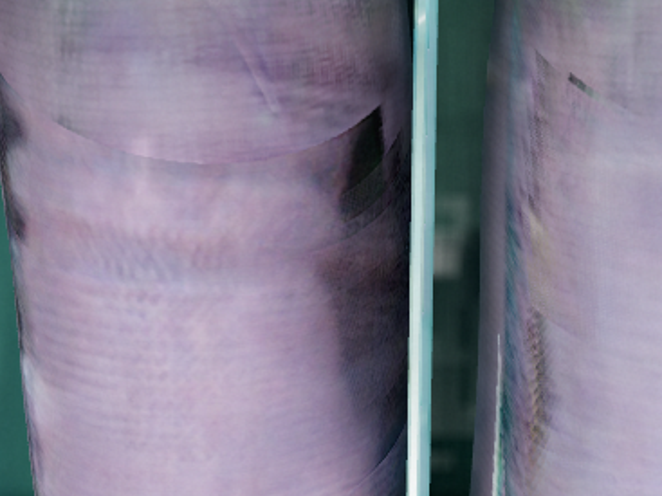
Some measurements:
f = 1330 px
Query: Please tell me the depth of the spot at pixel (x=587, y=491) as seen from the camera.
Result: ~140 mm
Query: Please tell me the depth of the spot at pixel (x=359, y=183) as seen from the camera.
Result: ~147 mm
Query: Please tell me the depth of the spot at pixel (x=514, y=195) as seen from the camera.
Result: ~138 mm
Query: Please tell me the depth of the spot at pixel (x=614, y=412) as seen from the camera.
Result: ~136 mm
Query: Please tell me the depth of the spot at pixel (x=143, y=2) as seen from the camera.
Result: ~133 mm
